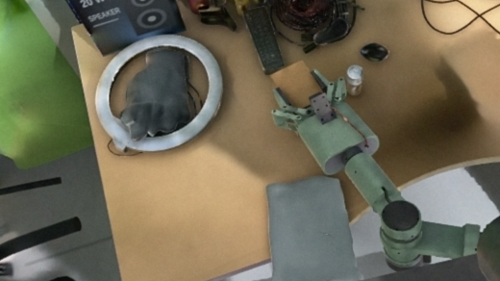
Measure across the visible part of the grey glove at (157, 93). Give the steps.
Real size ≈ 12.1 cm
Edge pixels: (126, 98), (187, 89)
Size in the image = sqrt((187 - 126)^2 + (98 - 89)^2) = 62 px
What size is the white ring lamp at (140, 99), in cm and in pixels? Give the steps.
Real size ≈ 24.8 cm
Edge pixels: (97, 113), (220, 75)
Size in the image = sqrt((220 - 97)^2 + (113 - 75)^2) = 129 px
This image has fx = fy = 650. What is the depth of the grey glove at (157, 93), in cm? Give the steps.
Depth = focal length * real size / size in the image = 650 * 12.1 / 62 = 126.9 cm
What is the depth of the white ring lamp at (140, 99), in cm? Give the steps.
Depth = focal length * real size / size in the image = 650 * 24.8 / 129 = 125.0 cm
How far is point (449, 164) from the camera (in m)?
1.142
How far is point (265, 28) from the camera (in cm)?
131.1
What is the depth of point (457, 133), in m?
1.170
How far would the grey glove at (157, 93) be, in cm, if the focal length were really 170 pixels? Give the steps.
Depth = focal length * real size / size in the image = 170 * 12.1 / 62 = 33.2 cm
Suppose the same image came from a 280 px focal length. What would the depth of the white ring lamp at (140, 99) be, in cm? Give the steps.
Depth = focal length * real size / size in the image = 280 * 24.8 / 129 = 53.8 cm
